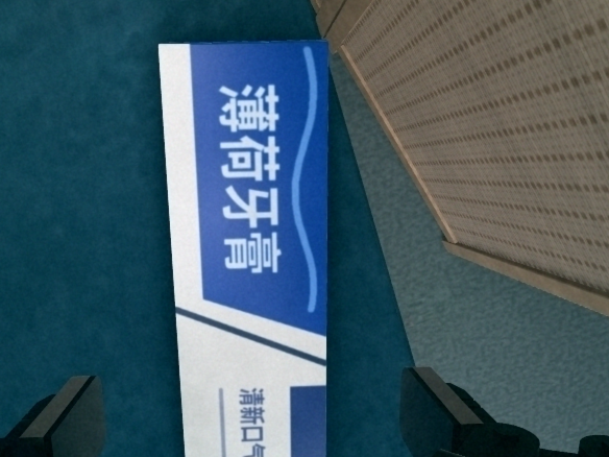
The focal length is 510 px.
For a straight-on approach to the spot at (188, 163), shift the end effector 0.02 metres to the left and 0.07 metres up.
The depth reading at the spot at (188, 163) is 0.20 metres.
